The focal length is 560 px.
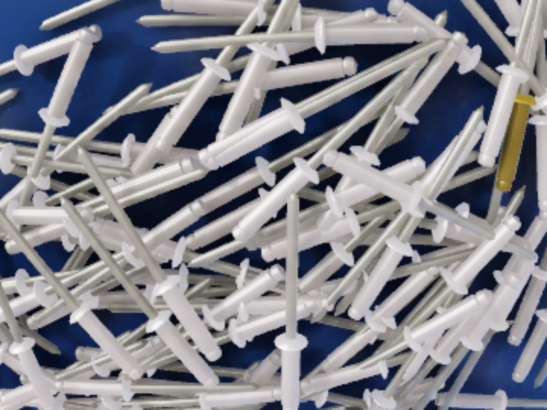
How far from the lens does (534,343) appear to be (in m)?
0.111

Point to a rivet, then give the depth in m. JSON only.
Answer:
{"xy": [265, 79], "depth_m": 0.091}

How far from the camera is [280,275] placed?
101 millimetres

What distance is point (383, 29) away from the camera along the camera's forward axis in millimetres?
85

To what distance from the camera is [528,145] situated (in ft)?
0.330

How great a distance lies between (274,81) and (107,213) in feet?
0.127

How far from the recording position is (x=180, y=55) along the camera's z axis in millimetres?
98

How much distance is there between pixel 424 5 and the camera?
0.093 metres

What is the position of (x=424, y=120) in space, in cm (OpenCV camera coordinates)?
(2.8, -1.6, 10.0)

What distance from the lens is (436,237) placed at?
0.327 feet

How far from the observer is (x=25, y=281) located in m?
0.107

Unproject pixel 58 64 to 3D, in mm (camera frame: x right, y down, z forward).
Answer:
(-42, -27, 100)
